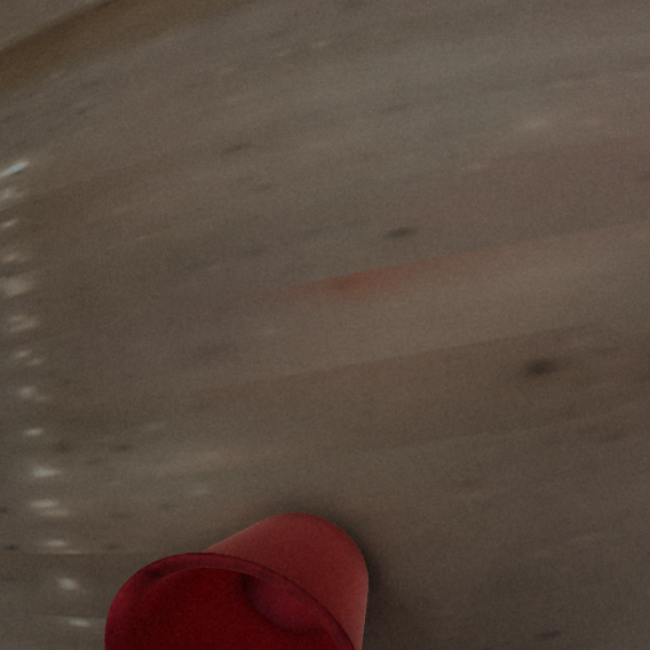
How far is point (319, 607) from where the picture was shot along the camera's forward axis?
13.3cm

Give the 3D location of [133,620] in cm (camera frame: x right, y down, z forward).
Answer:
(-5.6, 8.5, 15.1)

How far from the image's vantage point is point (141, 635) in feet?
0.513

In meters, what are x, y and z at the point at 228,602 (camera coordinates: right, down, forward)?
(-0.037, 0.105, 0.207)

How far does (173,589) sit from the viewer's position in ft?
0.560

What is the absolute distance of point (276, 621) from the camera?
0.217 m

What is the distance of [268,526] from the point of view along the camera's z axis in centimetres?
18.8

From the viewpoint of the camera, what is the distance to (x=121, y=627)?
147 mm

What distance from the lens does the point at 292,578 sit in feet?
0.474

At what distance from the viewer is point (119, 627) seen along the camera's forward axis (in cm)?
14.7

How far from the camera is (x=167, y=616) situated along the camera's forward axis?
17.1cm
